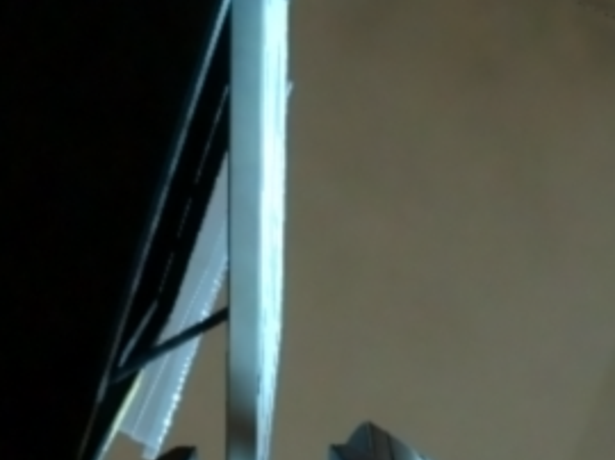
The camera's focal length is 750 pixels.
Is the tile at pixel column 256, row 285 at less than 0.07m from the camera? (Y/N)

N.

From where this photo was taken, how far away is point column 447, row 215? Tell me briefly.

About 0.931m.

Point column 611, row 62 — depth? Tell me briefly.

0.908m.

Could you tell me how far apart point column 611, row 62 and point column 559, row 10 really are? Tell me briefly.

I get 0.088m.

